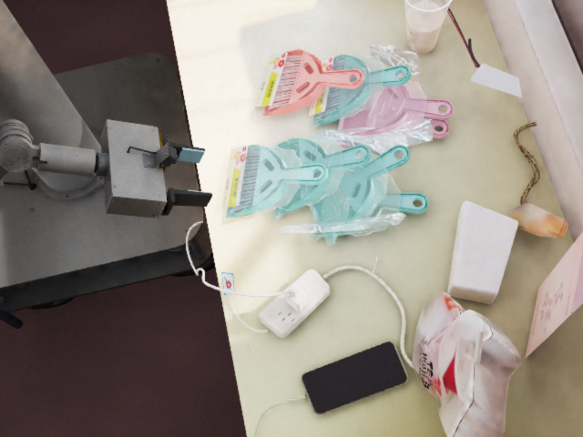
- Tell me how far it is between the coral red brush @ [303, 82] and the surface at [18, 287]. Report lengths in centimeters. Reply in plain English.
- In the real scene, the coral red brush @ [303, 82] and the surface at [18, 287] are separated by 93 centimeters, point to point.
- Tell me how far it is between the surface at [3, 143] and the surface at [87, 179]. Report lengths in centimeters. Reply in plain English.
- In the real scene, the surface at [3, 143] and the surface at [87, 179] are separated by 67 centimeters, point to point.
- Tell me how far it is between the surface at [492, 256] and the white plastic bag @ [469, 360]. Report lengths in centimeters. Reply in plain English.
- In the real scene, the surface at [492, 256] and the white plastic bag @ [469, 360] are separated by 21 centimeters, point to point.
- Tell me how far it is between the surface at [71, 299] and the surface at [413, 201]. Report lengths in centimeters. Reply in plain English.
- In the real scene, the surface at [71, 299] and the surface at [413, 201] are separated by 114 centimeters, point to point.
- Camera distance of the coral red brush @ [303, 82] in centimeters? Reply in plain English.
- In camera coordinates, the coral red brush @ [303, 82] has a depth of 139 centimeters.
- Distance of the white plastic bag @ [469, 360] from the lens in centimeters? Reply in plain English.
- Measured from the camera, the white plastic bag @ [469, 360] is 108 centimeters away.
- the depth at the surface at [18, 287] in centimeters? Reply in plain English.
- The surface at [18, 287] appears at a camera distance of 183 centimeters.
